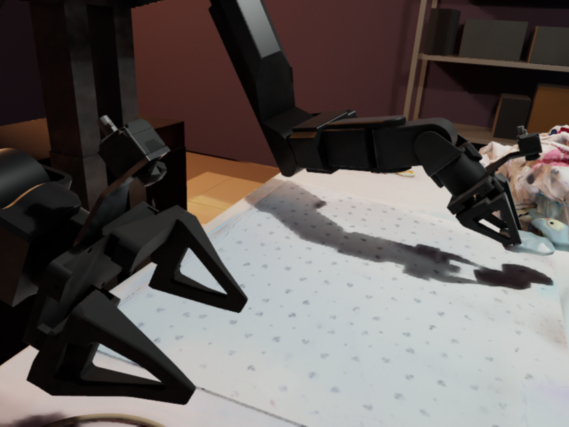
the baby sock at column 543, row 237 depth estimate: 25.1 inches
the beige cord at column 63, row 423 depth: 15.5 inches
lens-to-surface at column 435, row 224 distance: 33.1 inches
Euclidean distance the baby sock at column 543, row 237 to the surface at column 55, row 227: 24.4 inches
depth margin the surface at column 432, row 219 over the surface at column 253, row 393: 16.7 inches
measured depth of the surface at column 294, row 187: 38.7 inches
